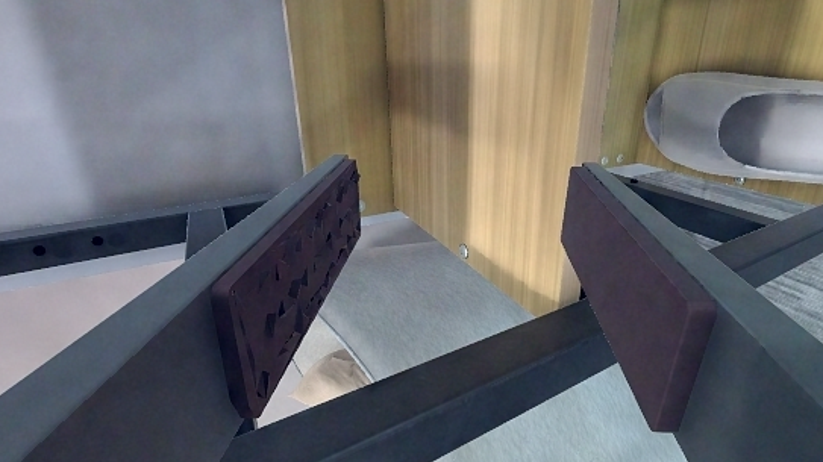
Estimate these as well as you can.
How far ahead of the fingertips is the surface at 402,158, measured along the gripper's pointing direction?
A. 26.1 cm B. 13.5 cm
A
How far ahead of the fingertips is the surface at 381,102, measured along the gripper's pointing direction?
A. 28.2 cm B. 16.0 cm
A
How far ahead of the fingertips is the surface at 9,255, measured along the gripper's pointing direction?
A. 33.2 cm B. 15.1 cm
B
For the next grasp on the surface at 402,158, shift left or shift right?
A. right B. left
B
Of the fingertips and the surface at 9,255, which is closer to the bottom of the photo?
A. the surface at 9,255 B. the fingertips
A
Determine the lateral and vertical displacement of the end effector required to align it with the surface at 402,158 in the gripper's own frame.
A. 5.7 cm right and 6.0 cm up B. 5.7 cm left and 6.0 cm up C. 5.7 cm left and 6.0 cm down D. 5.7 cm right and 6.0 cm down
C
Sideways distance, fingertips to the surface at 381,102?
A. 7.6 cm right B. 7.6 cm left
B
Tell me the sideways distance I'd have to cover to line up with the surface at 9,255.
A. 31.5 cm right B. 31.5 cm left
B
